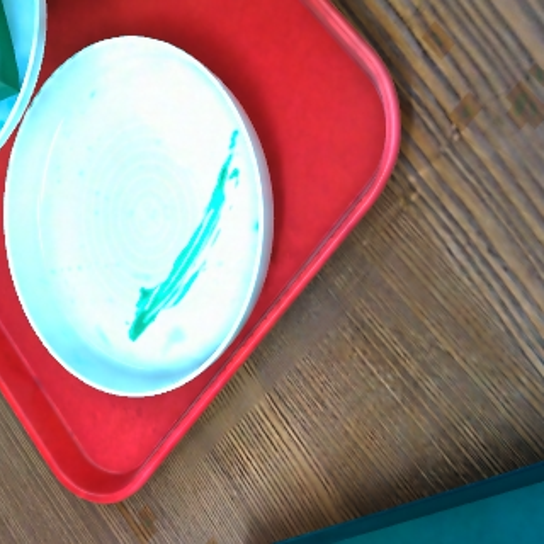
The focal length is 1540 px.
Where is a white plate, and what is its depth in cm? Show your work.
Location: (155, 162)
Edges: (138, 36), (138, 396)
Apparent size = 396 - 36 = 360 px
Physical size ~ 18.4 cm
Depth = focal length * physical size / apparent size = 1540 * 18.4 / 360 = 78.7 cm
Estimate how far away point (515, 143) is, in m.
0.655
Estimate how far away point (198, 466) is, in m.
0.791
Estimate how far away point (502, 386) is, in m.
0.664
